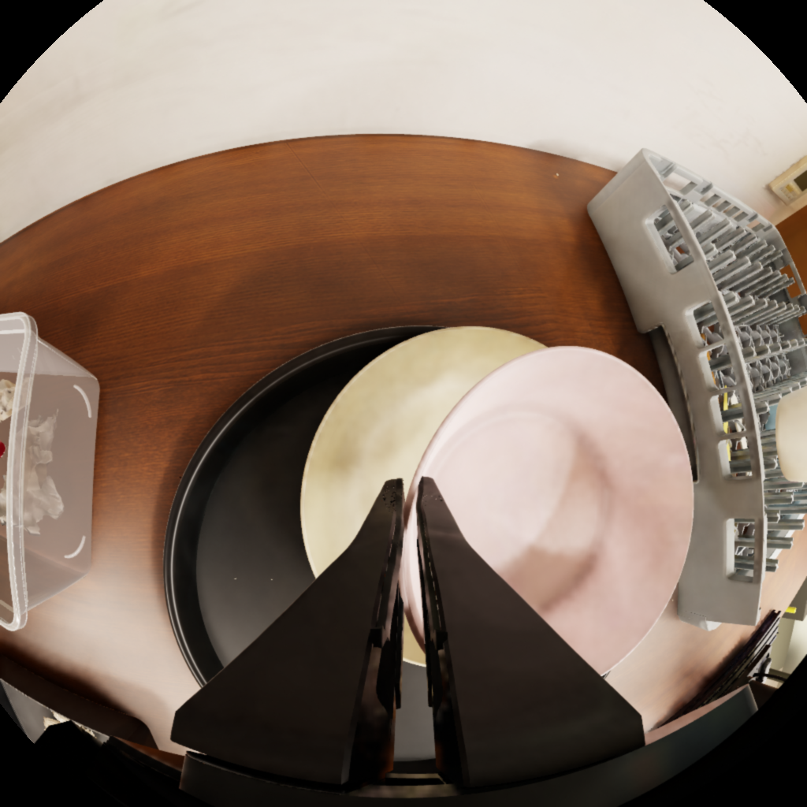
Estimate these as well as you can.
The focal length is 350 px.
1. Along the gripper's forward direction, how far do the fingertips have left to the grey dishwasher rack located at (643, 262), in centimeters? Use a full sentence.
In the pointing direction, the distance still to close between the jaws and the grey dishwasher rack located at (643, 262) is 22.4 centimeters.
2. Estimate the vertical offset, in the gripper frame, from the end-effector axis to the grey dishwasher rack located at (643, 262). I need it in centimeters. Use a full sentence.
In the wrist view, the vertical jog that puts the tool tip in line with the grey dishwasher rack located at (643, 262) is 5.6 centimeters up.
3. Do we move right or left to line up with the grey dishwasher rack located at (643, 262)? Use a full sentence.
Relative to the end effector, the grey dishwasher rack located at (643, 262) falls on the right.
